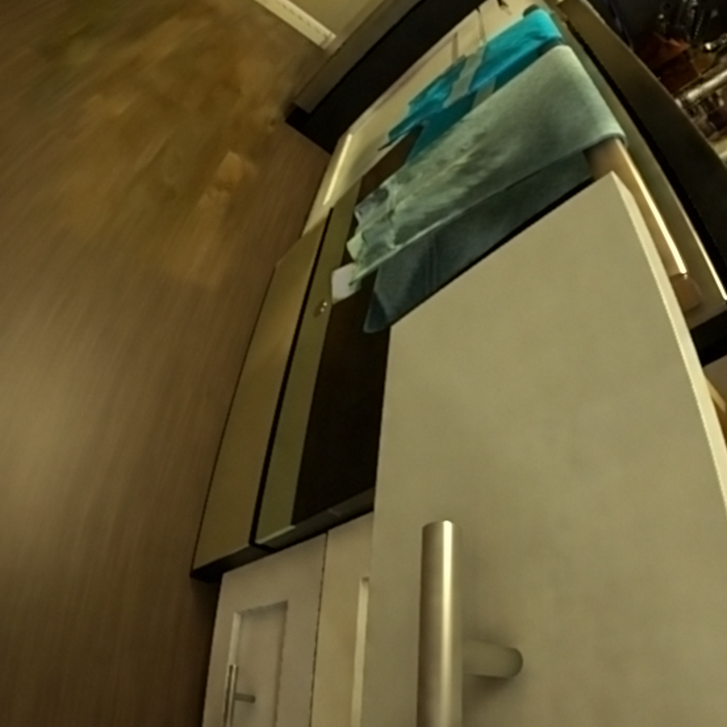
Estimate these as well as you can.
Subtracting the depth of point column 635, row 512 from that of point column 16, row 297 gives 706 mm.
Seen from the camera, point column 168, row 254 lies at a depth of 1111 mm.
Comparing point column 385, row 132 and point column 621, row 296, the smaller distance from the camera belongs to point column 621, row 296.
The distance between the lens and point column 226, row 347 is 1104 mm.
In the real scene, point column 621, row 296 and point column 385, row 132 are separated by 1141 mm, point to point.
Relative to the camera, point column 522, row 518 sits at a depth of 165 mm.
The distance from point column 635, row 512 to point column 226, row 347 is 1040 mm.
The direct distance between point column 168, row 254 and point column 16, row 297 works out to 361 mm.
